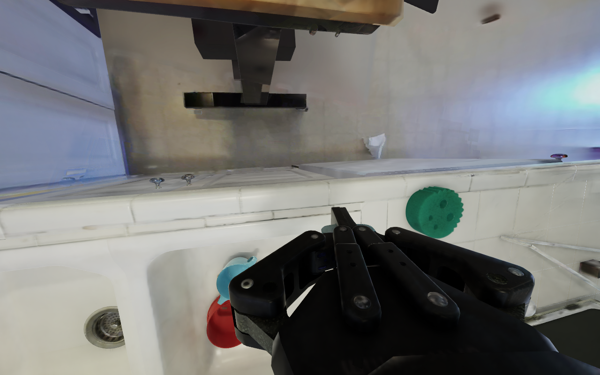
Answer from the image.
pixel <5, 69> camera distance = 538 mm.
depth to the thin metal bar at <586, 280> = 408 mm.
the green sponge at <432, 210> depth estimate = 372 mm.
